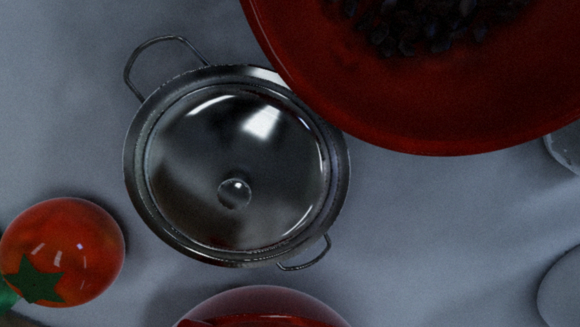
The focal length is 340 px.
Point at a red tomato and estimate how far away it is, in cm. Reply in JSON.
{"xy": [40, 239], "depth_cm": 17.1}
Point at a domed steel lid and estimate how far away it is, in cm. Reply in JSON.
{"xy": [210, 185], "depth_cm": 14.8}
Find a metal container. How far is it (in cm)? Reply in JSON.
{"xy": [192, 49], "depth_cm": 13.9}
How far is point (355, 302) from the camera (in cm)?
24.3
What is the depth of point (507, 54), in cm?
15.0
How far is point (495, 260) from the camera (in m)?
0.227
